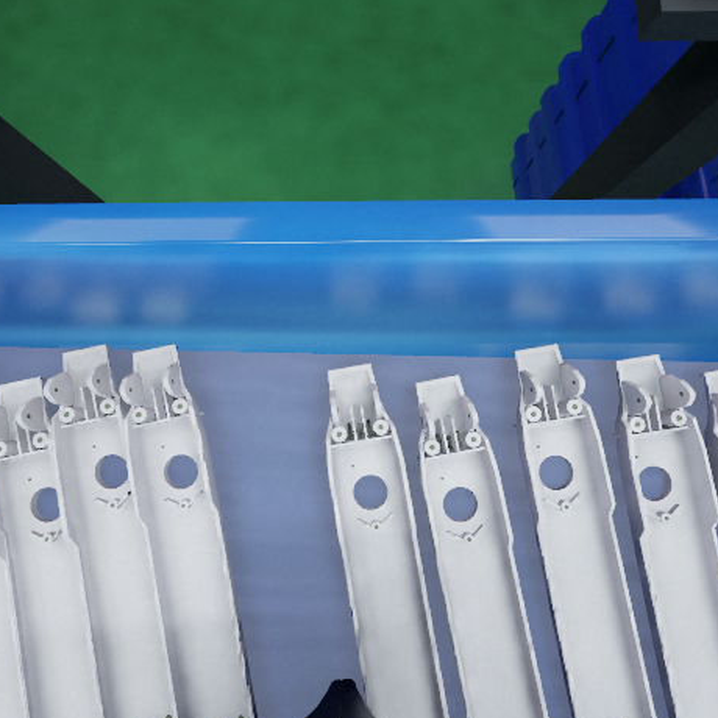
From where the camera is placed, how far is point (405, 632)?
147 millimetres

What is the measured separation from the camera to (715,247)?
9.9cm

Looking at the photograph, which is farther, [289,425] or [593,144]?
[593,144]

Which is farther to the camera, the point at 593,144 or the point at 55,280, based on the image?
the point at 593,144

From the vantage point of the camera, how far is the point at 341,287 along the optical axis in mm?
119

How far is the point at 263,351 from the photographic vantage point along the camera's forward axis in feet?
0.549

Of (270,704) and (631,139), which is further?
(631,139)

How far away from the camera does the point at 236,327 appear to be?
15.2cm

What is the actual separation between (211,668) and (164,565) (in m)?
0.043

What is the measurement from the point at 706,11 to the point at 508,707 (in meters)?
0.270

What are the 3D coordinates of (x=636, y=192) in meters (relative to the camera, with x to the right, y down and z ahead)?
(0.217, -0.130, 0.312)

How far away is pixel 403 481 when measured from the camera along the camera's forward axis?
0.142 metres

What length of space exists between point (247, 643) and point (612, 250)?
0.180 m

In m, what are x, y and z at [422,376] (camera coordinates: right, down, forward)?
(0.026, 0.007, 0.161)

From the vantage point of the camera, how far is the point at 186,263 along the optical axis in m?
0.103

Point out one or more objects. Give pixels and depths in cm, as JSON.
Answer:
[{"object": "long plastic shell", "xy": [89, 440], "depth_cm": 15.2}, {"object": "long plastic strip", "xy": [682, 604], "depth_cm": 14.9}, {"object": "tray", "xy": [570, 158], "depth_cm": 69.0}]

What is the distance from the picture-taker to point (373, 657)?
0.478ft

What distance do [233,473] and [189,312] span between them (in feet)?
0.215
